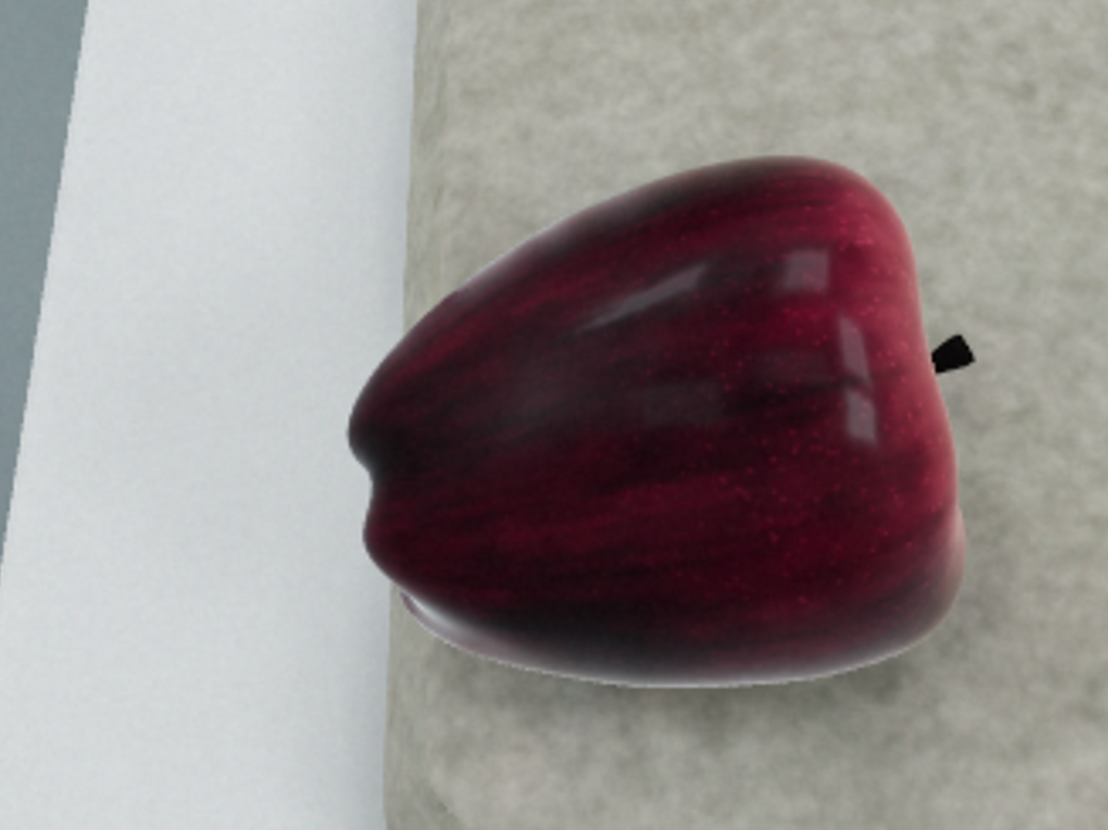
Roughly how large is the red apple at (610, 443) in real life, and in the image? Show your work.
True size ≈ 6.9 cm
Edges: (369, 481), (941, 392)
Apparent size = √((941 − 369)² + (481 − 392)²) = 579 px
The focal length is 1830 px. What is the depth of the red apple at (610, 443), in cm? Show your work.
Depth = focal length × true size / apparent size = 1830 × 6.9 / 579 = 21.8 cm
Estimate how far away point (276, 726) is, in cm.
31.5
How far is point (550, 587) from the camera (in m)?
0.218
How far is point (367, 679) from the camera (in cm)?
31.6
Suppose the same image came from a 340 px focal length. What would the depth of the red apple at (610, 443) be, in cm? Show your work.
Depth = focal length × true size / apparent size = 340 × 6.9 / 579 = 4.1 cm
